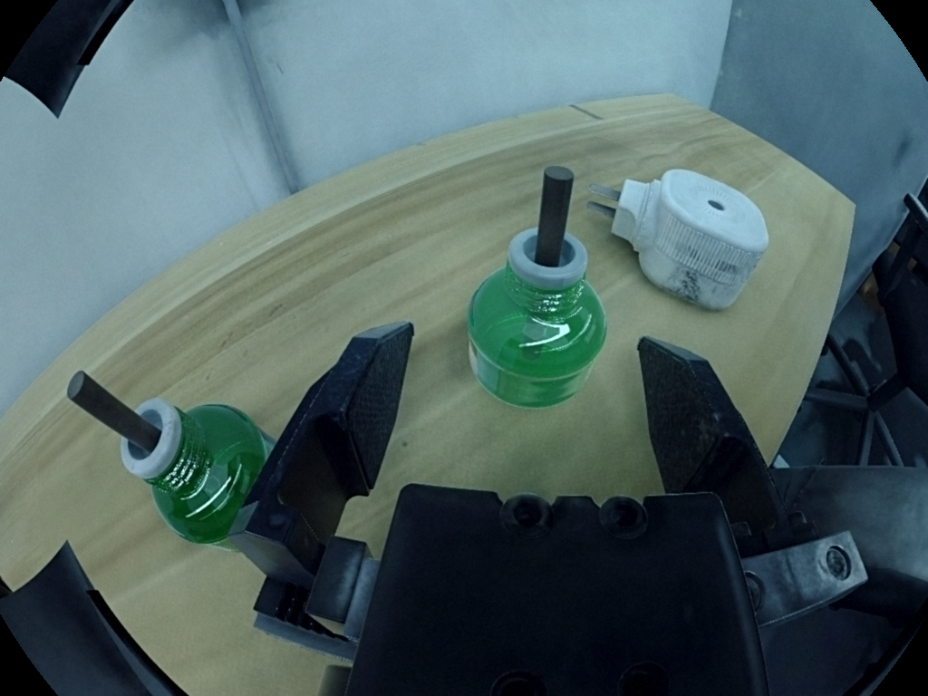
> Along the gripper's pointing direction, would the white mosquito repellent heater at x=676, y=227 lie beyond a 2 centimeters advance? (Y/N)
Y
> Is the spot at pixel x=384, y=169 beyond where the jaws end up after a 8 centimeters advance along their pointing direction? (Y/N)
Y
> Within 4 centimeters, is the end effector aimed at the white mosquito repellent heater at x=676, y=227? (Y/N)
N
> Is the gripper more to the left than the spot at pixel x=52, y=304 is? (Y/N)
N
